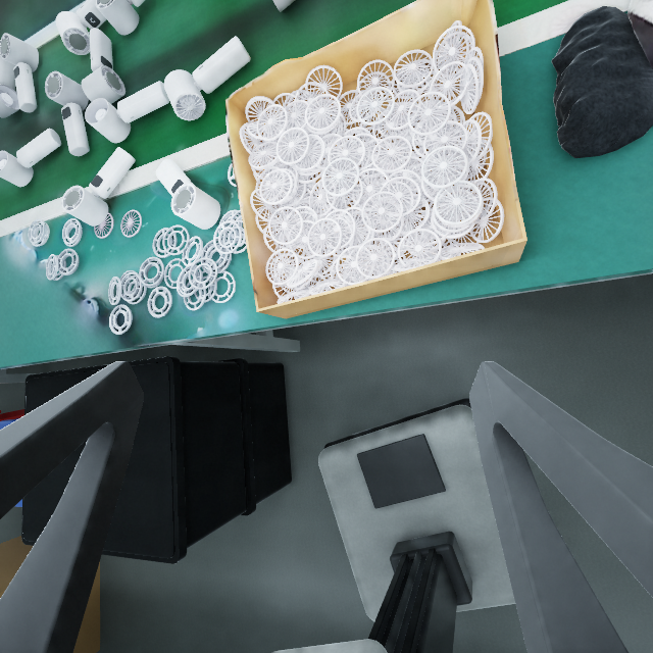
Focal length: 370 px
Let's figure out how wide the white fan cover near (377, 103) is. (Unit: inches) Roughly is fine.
2
